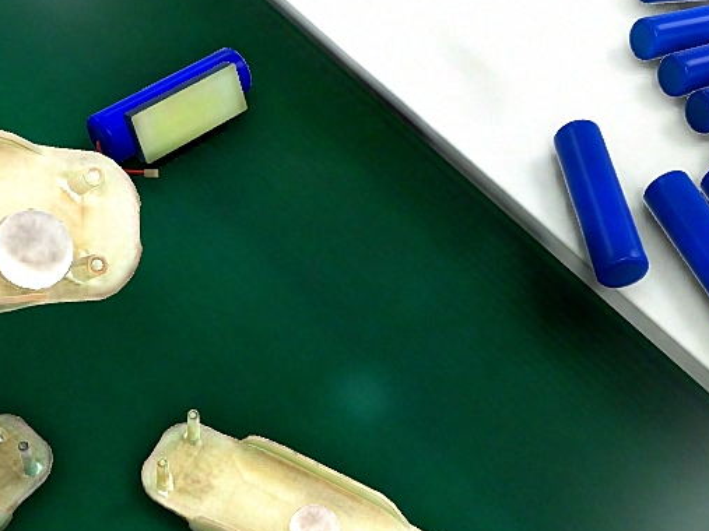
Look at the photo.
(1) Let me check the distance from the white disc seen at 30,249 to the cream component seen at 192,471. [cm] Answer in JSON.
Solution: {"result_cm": 13.1}
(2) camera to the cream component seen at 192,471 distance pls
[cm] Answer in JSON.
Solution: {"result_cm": 29.2}
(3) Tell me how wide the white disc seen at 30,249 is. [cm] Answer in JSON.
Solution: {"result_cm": 1.5}
